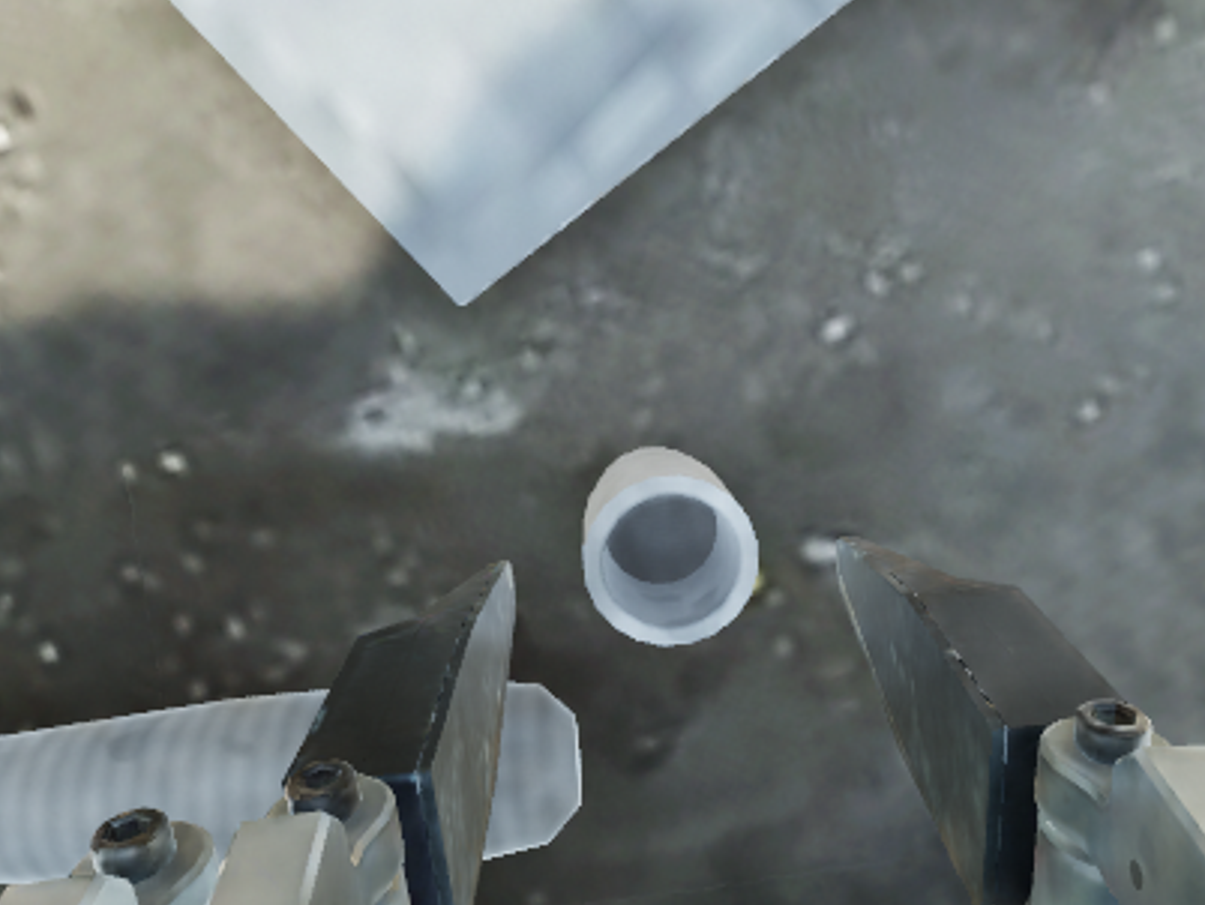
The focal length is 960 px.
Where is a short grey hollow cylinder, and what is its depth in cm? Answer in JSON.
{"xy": [657, 516], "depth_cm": 16.8}
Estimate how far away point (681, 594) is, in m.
0.16
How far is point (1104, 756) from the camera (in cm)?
7.2
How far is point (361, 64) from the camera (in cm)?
16.2
